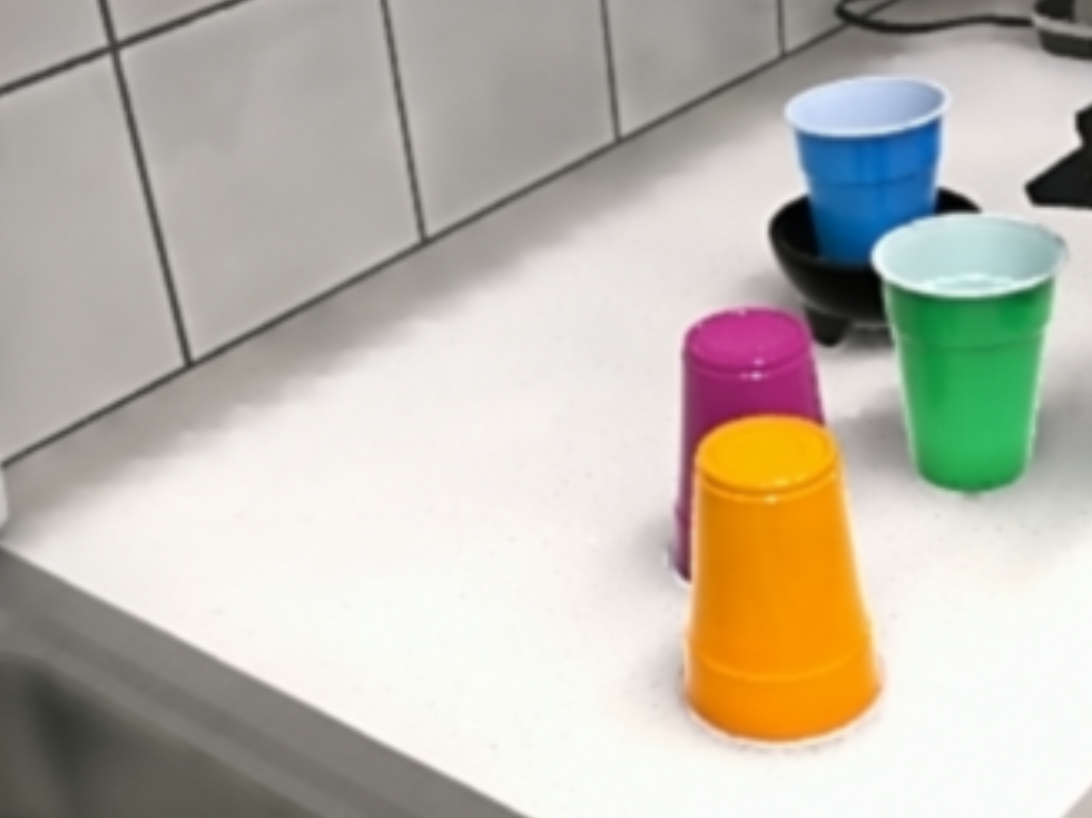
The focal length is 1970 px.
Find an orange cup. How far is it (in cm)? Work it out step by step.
Location: (753, 602)
Opposite edges: (781, 417), (781, 750)
Span in pixels = 750 - 417 = 333 px
Real span ≈ 13.9 cm
Distance = focal length * real span / span in pixels = 1970 * 13.9 / 333 = 82.2 cm
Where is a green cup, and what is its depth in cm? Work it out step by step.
Location: (956, 312)
Opposite edges: (970, 214), (970, 489)
Span in pixels = 489 - 214 = 275 px
Real span ≈ 13.7 cm
Distance = focal length * real span / span in pixels = 1970 * 13.7 / 275 = 98.1 cm
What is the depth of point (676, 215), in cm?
132.3
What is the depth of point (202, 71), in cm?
114.6
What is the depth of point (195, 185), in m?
1.163
